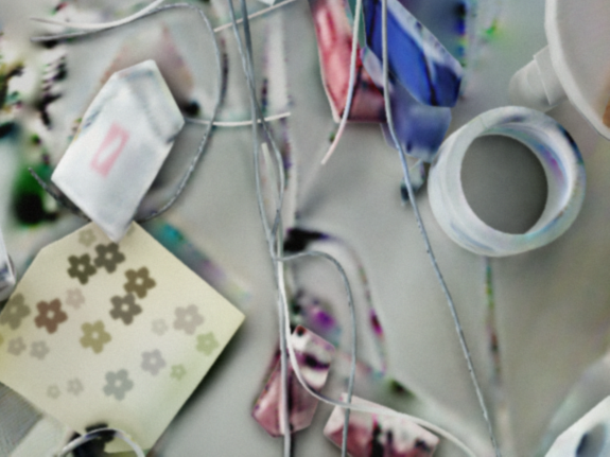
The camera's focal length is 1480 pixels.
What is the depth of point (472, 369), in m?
1.040
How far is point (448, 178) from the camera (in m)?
1.011
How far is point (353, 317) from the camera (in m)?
1.042
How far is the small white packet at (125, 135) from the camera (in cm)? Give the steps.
Physical size ≈ 11.1 cm
Edge pixels: (84, 213), (160, 73)
Size in pixels = sqrt((160 - 84)^2 + (213 - 73)^2) = 159 px
Depth = focal length * physical size / size in pixels = 1480 * 11.1 / 159 = 103.3 cm
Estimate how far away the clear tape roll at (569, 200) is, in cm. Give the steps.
Physical size ≈ 11.0 cm
Edge pixels: (430, 206), (581, 156)
Size in pixels = sqrt((581 - 430)^2 + (206 - 156)^2) = 159 px
Depth = focal length * physical size / size in pixels = 1480 * 11.0 / 159 = 102.4 cm
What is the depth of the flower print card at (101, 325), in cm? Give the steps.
Physical size ≈ 14.1 cm
Edge pixels: (24, 273), (196, 388)
Size in pixels = sqrt((196 - 24)^2 + (388 - 273)^2) = 207 px
Depth = focal length * physical size / size in pixels = 1480 * 14.1 / 207 = 100.8 cm
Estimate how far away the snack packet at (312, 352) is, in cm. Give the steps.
Physical size ≈ 2.8 cm
Edge pixels: (301, 371), (322, 338)
Size in pixels = sqrt((322 - 301)^2 + (371 - 338)^2) = 39 px
Depth = focal length * physical size / size in pixels = 1480 * 2.8 / 39 = 106.3 cm
